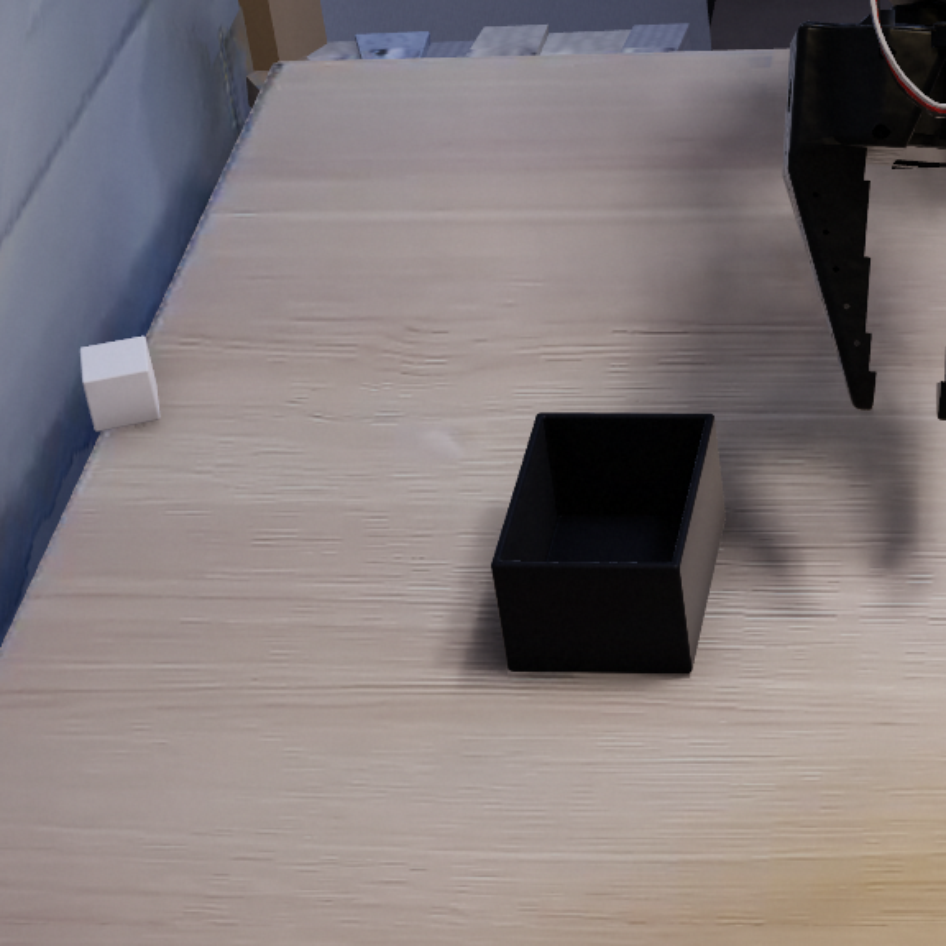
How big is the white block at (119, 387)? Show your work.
Physical size ≈ 2.6 cm
Endpoints: (111, 341), (127, 425)
Size in pixels = sqrt((127 - 111)^2 + (425 - 341)^2) = 86 px
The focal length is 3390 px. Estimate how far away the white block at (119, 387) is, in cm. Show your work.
Depth = focal length * physical size / size in pixels = 3390 * 2.6 / 86 = 102.5 cm
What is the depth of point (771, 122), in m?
1.14
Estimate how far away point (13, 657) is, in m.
0.93
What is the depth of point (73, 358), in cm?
116.2
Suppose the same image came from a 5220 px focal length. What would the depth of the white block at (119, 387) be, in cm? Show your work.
Depth = focal length * physical size / size in pixels = 5220 * 2.6 / 86 = 157.8 cm
